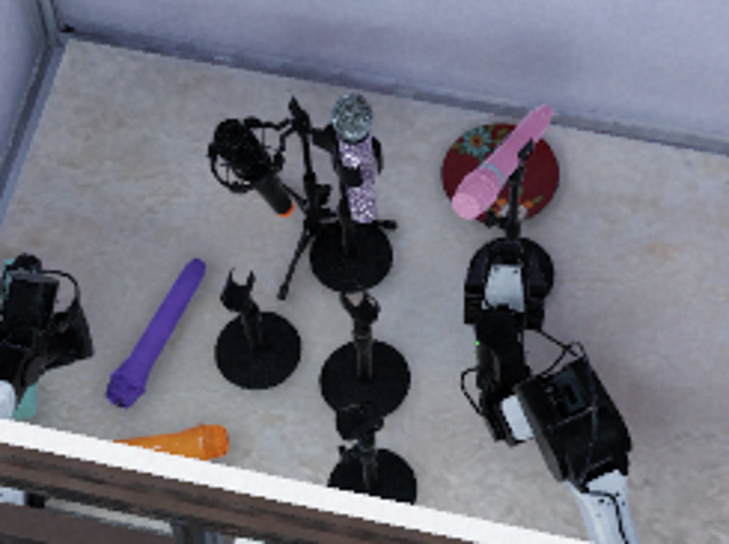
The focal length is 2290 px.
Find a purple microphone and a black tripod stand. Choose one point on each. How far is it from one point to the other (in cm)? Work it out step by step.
Purple microphone: pixel (129, 381), depth ≈ 297.0 cm
Black tripod stand: pixel (316, 194), depth ≈ 307.0 cm
Difference in the image plane ≈ 34.4 cm
Depth difference = 307.0 − 297.0 = 10.0 cm
Total distance = √(difference in the image plane² + depth difference²) = √(34.4² + 10.0²) = 35.8 cm
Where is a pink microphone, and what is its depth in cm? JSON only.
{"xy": [489, 173], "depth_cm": 270.1}
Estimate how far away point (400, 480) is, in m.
2.923
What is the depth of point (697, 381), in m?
2.984
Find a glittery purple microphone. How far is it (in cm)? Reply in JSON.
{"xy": [343, 117], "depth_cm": 271.0}
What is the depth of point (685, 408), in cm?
296.7
